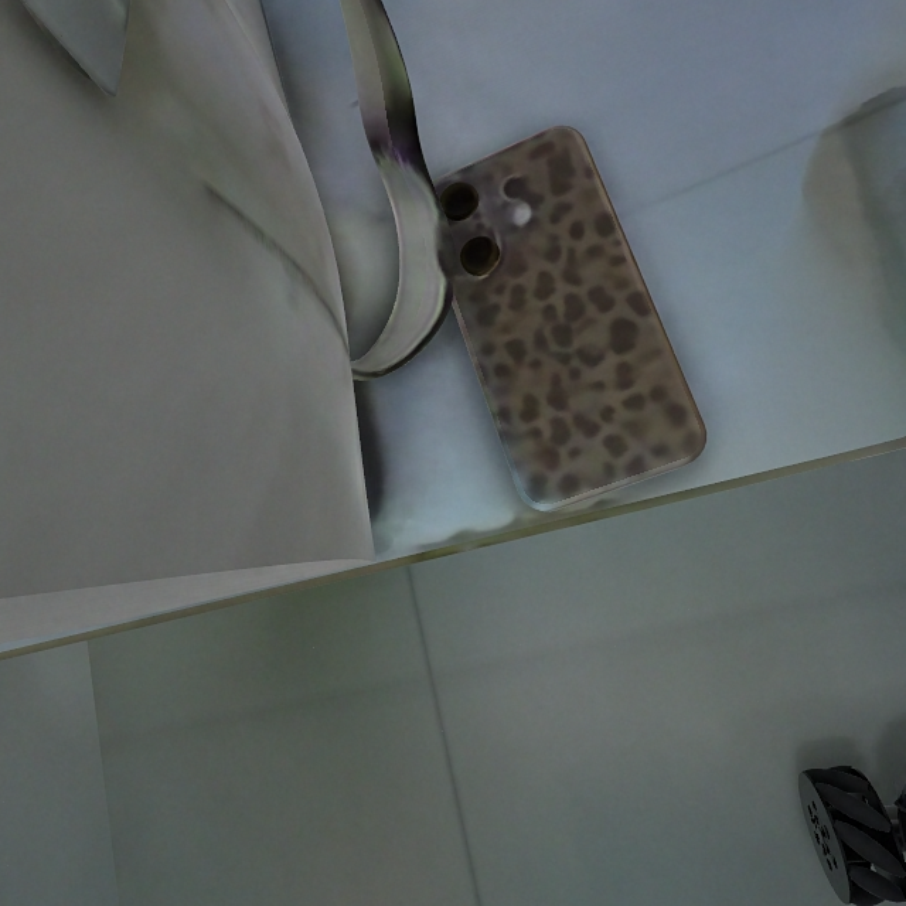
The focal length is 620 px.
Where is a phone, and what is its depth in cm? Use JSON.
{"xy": [534, 313], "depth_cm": 25.0}
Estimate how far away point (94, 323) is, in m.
0.09
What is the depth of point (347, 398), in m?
0.20
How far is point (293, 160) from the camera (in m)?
0.18
